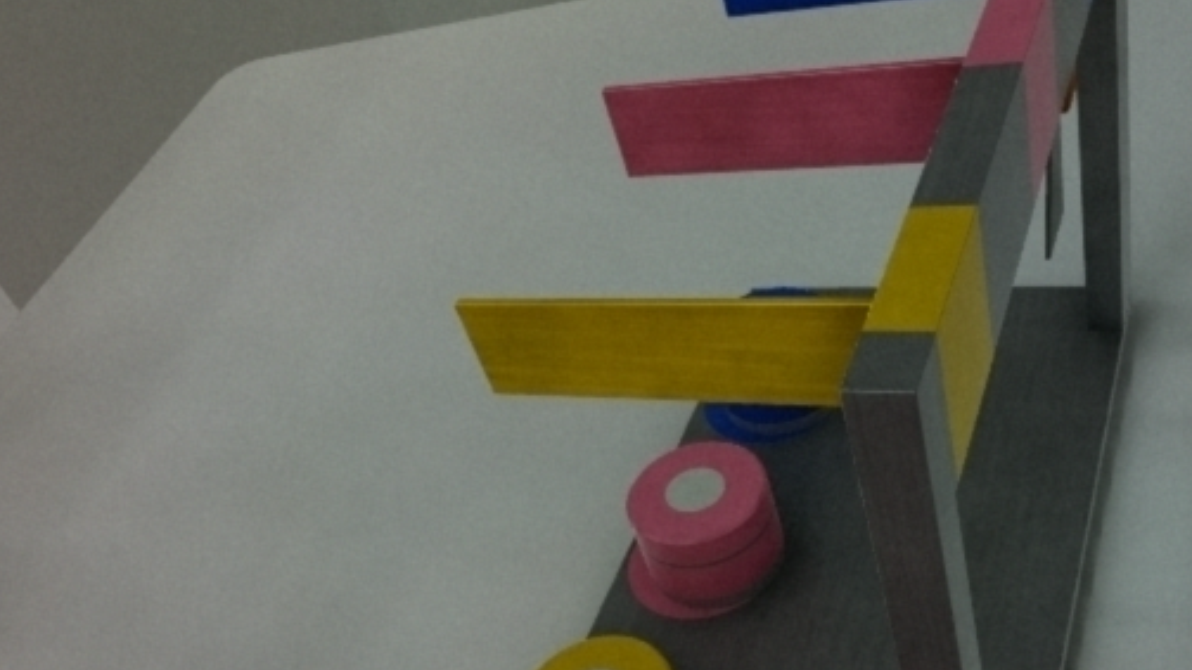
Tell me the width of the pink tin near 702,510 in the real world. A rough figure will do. Probably around 0.04m.
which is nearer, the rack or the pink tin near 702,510 Pretty sure it's the rack.
